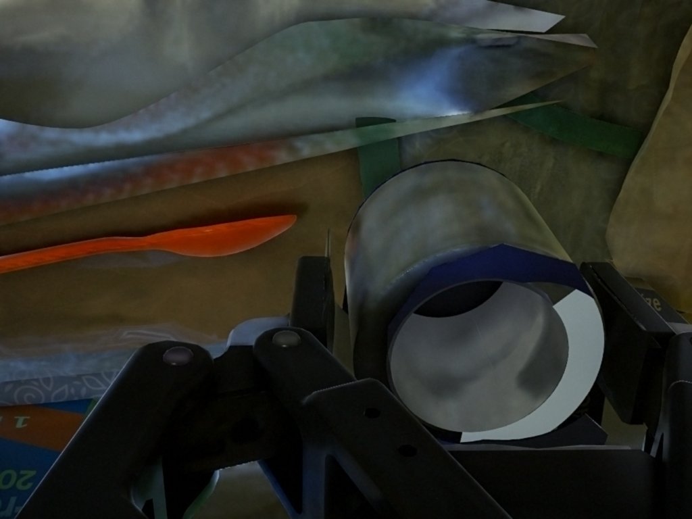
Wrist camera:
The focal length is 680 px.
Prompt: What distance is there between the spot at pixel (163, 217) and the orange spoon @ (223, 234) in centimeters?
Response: 4 centimeters.

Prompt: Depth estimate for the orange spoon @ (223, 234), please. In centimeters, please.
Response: 23 centimeters.

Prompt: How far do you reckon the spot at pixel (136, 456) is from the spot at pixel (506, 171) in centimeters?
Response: 19 centimeters.

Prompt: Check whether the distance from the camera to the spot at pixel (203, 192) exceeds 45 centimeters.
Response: No.

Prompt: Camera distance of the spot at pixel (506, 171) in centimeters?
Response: 25 centimeters.

